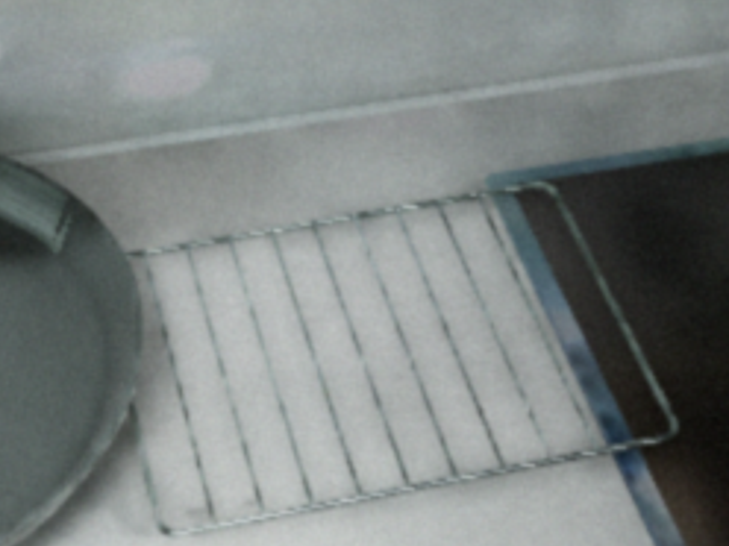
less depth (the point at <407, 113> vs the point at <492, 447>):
The point at <492, 447>.
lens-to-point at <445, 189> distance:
0.806 m.
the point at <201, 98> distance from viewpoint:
0.810 m.
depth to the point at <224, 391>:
0.709 m.
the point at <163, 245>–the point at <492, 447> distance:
0.185 m.
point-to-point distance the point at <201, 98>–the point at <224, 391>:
0.170 m.
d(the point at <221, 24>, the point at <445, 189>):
0.132 m.
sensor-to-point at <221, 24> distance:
0.783 m.
